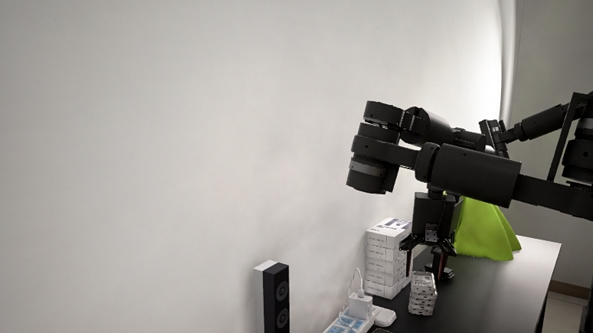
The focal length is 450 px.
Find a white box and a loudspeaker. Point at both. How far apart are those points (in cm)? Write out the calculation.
White box: pixel (379, 255), depth ≈ 121.2 cm
Loudspeaker: pixel (273, 287), depth ≈ 77.8 cm
Offset across the image ≈ 20.4 cm
Depth offset = 121.2 - 77.8 = 43.4 cm
Distance = √(offset across the image² + depth offset²) = √(20.4² + 43.4²) = 48.0 cm
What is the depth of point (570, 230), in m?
2.78
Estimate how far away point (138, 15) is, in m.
0.56
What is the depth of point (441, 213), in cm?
106.7
